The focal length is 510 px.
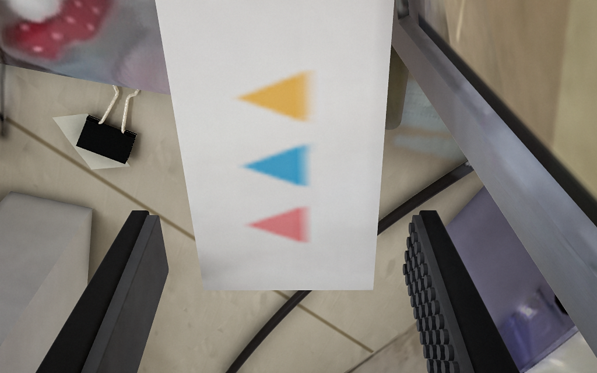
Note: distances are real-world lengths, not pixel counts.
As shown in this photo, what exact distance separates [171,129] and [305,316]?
15.3 centimetres

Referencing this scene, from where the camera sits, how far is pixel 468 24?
109 mm

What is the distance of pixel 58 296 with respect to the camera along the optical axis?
268mm

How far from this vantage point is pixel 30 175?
28.2 centimetres

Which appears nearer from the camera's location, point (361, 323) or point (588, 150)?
point (588, 150)

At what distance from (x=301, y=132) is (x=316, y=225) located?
0.086ft

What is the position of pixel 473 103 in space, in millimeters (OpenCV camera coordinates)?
(36, -17, 105)

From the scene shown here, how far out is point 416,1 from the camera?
15.2 cm

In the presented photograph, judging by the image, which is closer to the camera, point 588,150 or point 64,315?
point 588,150

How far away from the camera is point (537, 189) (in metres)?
0.079

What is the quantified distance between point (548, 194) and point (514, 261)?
0.592 ft

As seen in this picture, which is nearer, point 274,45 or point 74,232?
point 274,45

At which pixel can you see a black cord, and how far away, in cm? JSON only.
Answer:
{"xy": [401, 209], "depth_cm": 28.6}

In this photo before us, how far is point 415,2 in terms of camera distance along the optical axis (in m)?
0.153

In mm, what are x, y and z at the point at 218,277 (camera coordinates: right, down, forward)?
(-22, 24, 138)

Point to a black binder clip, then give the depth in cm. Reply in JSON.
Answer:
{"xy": [107, 147], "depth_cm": 26.2}

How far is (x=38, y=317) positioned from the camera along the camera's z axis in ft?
0.807

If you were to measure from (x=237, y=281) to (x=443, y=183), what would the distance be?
16.9cm

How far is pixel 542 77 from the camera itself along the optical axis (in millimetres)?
78
